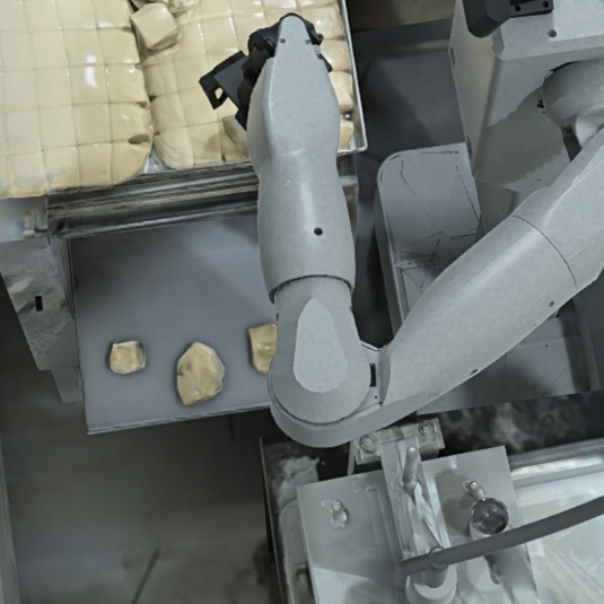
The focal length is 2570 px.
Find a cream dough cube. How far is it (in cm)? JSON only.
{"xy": [156, 25], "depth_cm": 325.0}
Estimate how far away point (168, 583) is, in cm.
412.7
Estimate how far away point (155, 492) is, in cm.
417.3
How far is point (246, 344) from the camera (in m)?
3.58
